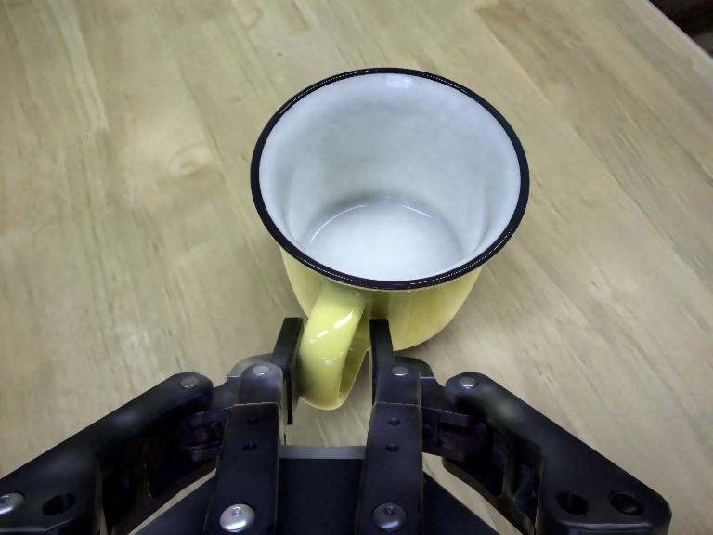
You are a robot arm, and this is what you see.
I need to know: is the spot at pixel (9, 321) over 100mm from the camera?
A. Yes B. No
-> A
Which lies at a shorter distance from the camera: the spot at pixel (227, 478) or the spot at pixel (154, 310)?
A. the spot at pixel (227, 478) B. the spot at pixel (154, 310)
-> A
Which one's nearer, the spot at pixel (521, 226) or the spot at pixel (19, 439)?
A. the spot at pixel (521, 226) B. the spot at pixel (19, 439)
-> B
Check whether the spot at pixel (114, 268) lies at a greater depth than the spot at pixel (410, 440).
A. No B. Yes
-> B
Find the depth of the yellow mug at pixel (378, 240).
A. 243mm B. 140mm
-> A
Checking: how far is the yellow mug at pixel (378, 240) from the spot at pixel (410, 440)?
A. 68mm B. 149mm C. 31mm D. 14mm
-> B
